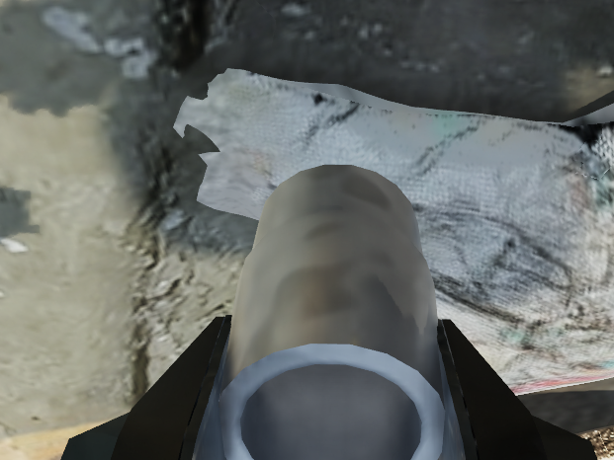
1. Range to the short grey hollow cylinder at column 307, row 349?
100 millimeters.
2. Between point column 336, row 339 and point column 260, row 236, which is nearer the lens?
Point column 336, row 339.
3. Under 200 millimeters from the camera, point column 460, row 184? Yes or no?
No.
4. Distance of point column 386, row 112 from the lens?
340 millimeters.
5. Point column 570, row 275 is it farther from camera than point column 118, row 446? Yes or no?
Yes.
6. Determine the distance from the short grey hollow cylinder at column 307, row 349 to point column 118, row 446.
22 millimeters.
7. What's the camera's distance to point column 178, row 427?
91 millimeters.
